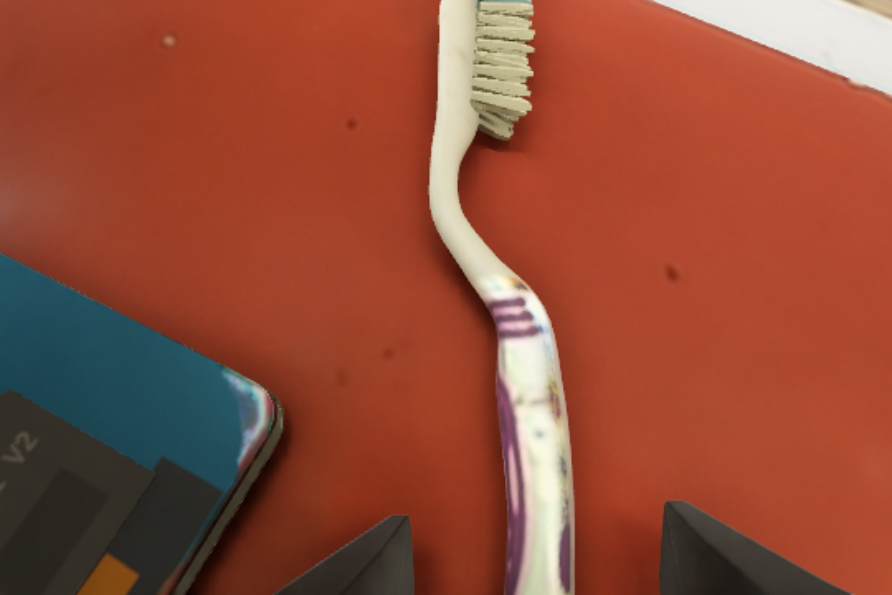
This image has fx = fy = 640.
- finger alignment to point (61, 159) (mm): left 91, up 50
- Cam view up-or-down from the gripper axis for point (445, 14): up
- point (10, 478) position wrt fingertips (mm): left 80, up 6, forward 9
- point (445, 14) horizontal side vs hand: left
